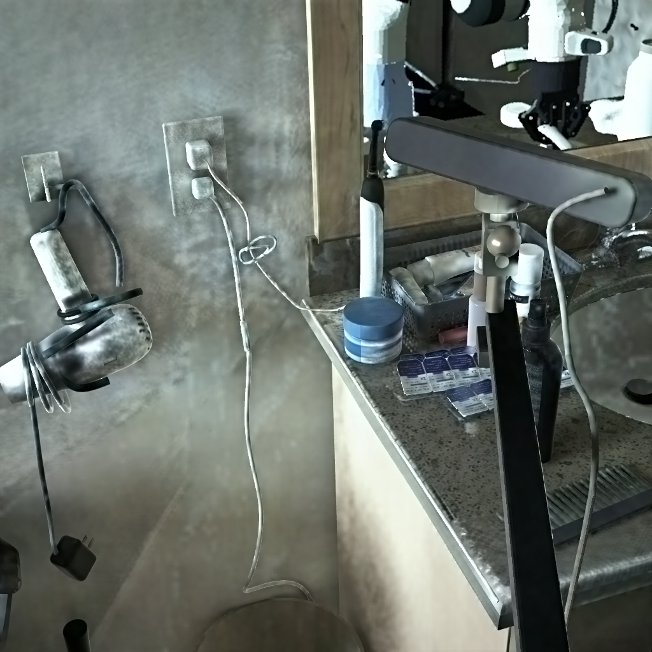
whats closer to the camera the wide toothed comb at [639, 495] or the electric toothbrush at [372, 240] Answer: The wide toothed comb
What depth does the camera see the wall mounted hair dryer at [95, 358] at? Answer: Approx. 111.1 cm
What's the distance to point [167, 542] from the camera position? Answer: Approx. 138.3 cm
depth from camera for point [454, 204] Answer: Approx. 123.6 cm
Which is nearest the camera out of point [619, 93] and point [510, 177]? Answer: Point [510, 177]
Determine the additional camera distance of point [287, 468] over point [25, 190]. Answer: Approx. 32.2 cm
